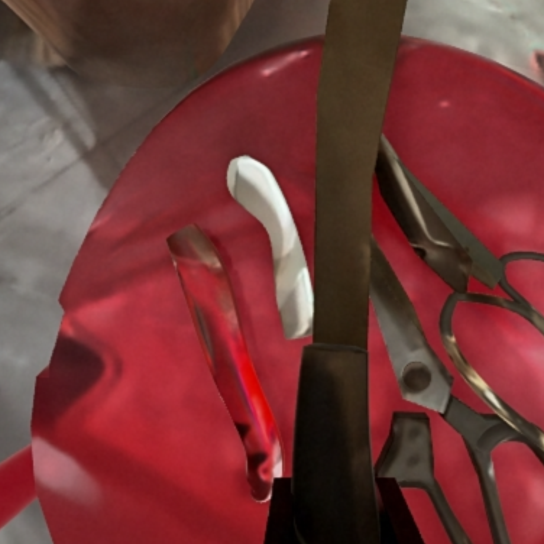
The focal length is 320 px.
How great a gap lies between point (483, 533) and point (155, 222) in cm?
23.1

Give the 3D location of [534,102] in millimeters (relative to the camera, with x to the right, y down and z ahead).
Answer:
(142, -92, 149)

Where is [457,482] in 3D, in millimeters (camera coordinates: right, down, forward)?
(96, 106, 164)

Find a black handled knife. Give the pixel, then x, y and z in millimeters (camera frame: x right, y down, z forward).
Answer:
(349,102), at (27, -59, 102)

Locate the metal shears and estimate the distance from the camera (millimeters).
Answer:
(430, 216), 148 millimeters

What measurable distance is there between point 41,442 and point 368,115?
223 mm

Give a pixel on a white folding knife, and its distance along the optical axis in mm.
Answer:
(266, 196), 162 mm

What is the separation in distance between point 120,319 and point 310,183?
124 millimetres

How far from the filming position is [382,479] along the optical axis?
10.1 centimetres

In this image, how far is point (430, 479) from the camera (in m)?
0.156

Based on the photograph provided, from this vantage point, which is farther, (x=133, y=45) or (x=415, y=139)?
(x=133, y=45)

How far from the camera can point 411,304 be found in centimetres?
15.8

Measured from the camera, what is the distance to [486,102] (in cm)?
15.2

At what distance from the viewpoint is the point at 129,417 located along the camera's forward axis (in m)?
0.181

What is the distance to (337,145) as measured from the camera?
4.04 inches

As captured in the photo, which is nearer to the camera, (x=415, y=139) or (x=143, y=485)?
(x=415, y=139)

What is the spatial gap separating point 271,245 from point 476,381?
0.118 metres

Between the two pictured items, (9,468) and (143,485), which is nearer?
(143,485)

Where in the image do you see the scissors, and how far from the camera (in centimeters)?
[410,366], 15.6 centimeters

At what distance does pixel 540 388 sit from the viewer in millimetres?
157

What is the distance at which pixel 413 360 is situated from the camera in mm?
157
